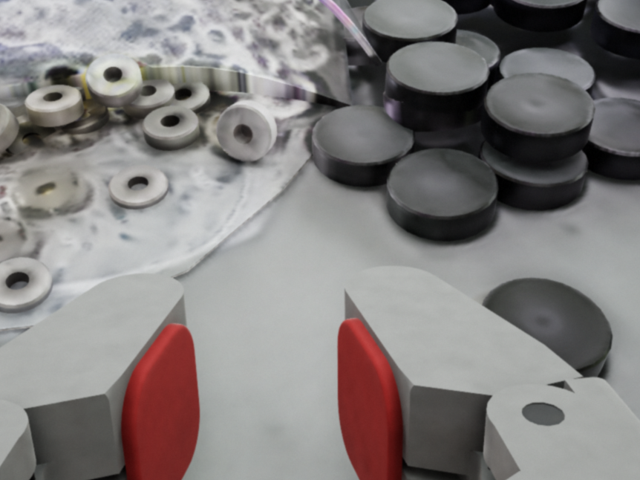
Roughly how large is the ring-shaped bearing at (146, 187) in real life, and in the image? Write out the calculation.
Actual span ≈ 1.9 cm
Edge pixels: (108, 187), (168, 187)
Apparent span = 168 - 108 = 60 px
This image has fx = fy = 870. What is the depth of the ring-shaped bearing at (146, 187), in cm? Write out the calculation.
Depth = focal length · actual span / apparent span = 870 · 1.9 / 60 = 27.6 cm
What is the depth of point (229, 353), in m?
0.23
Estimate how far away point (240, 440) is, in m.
0.21
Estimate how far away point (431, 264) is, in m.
0.25
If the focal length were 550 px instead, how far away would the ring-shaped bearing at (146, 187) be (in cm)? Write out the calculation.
Depth = focal length · actual span / apparent span = 550 · 1.9 / 60 = 17.4 cm
